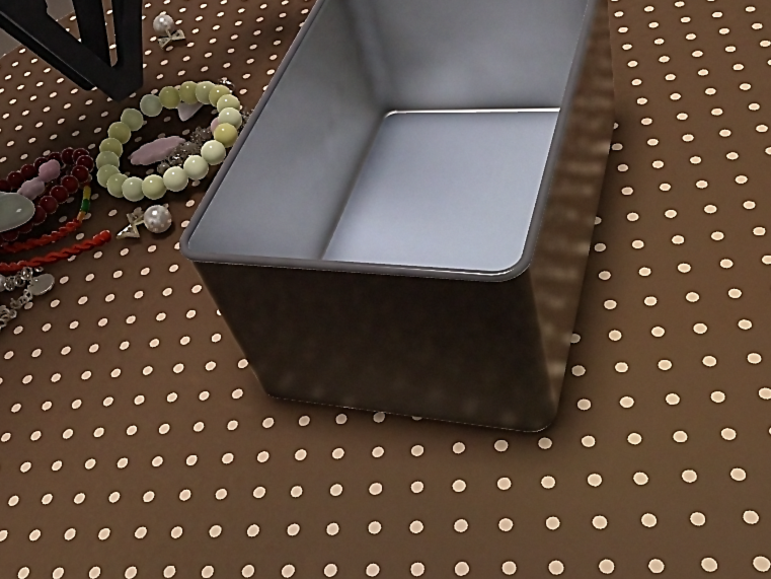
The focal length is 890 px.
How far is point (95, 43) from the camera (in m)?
0.392
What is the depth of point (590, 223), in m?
0.291
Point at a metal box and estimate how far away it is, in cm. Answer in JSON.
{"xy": [434, 203], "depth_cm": 33.0}
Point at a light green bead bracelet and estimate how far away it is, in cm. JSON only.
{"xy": [211, 151], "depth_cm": 36.5}
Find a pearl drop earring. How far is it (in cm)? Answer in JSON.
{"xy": [162, 219], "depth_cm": 35.4}
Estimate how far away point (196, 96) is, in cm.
40.3
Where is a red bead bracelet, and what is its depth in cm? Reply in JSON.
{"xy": [51, 169], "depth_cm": 38.8}
